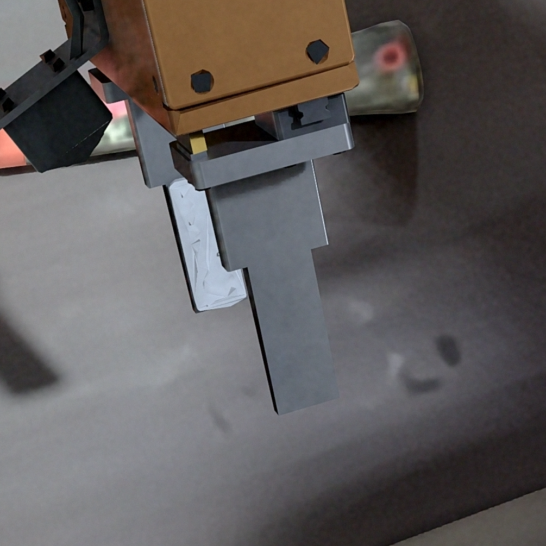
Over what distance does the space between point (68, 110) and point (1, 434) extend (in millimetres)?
180

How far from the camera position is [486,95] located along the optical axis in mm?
695

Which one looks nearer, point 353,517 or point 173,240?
point 353,517

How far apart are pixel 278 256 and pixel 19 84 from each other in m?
0.087

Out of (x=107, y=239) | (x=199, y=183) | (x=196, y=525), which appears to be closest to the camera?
(x=199, y=183)

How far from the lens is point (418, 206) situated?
675 mm

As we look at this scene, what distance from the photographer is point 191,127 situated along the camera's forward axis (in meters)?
0.427

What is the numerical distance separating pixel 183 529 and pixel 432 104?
0.588 ft

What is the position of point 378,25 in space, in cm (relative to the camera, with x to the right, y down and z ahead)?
(3.7, -8.6, 68.2)

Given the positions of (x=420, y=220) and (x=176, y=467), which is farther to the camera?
(x=420, y=220)

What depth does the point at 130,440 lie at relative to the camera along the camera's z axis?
25.02 inches

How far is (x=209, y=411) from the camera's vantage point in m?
0.640

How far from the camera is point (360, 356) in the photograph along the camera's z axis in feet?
2.133

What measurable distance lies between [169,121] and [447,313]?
0.814ft

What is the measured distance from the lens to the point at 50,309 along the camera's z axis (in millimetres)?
655

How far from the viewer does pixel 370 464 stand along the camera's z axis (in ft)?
2.079

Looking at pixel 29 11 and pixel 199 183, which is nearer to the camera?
pixel 199 183

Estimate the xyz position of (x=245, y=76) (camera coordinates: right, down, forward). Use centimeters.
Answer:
(-0.6, -4.3, 42.7)

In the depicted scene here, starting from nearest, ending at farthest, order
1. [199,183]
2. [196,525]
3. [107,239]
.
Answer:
1. [199,183]
2. [196,525]
3. [107,239]

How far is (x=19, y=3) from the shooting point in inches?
27.86

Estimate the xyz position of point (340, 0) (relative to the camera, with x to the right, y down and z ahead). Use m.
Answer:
(0.015, -0.060, 0.428)

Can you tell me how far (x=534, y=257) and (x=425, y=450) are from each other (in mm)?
81

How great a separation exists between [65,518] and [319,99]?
0.235 meters
